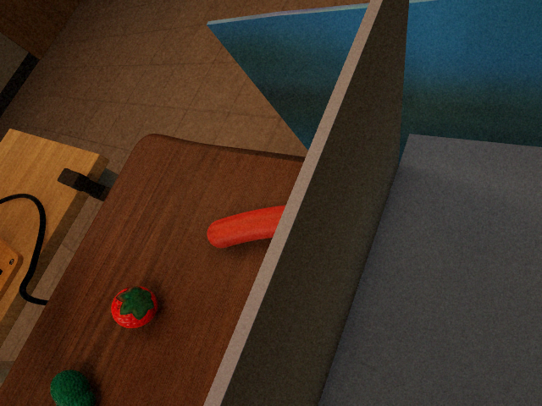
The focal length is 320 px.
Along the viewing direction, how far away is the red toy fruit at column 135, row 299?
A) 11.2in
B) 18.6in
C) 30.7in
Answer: A)
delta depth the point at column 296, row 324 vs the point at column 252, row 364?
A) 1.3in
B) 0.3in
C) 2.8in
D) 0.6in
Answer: A)
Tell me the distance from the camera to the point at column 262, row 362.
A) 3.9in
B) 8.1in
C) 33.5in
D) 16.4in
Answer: A)
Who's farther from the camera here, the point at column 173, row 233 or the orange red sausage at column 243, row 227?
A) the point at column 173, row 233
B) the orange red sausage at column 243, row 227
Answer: A)
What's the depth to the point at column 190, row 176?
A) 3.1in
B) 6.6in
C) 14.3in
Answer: C)
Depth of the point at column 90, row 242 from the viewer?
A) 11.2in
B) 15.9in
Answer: B)
